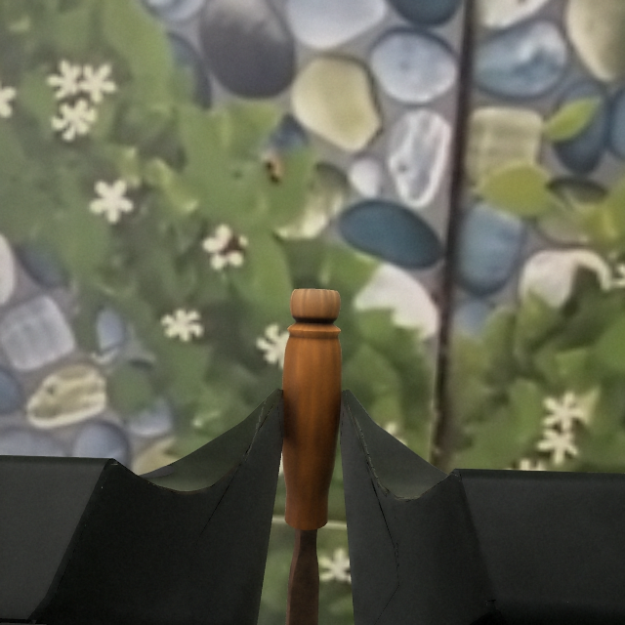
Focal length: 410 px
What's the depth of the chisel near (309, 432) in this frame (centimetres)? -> Approximately 14 centimetres.
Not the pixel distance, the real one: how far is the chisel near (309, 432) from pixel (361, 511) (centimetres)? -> They're about 5 centimetres apart.
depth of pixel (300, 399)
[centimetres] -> 14 centimetres.
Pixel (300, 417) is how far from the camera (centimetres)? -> Roughly 14 centimetres from the viewpoint.
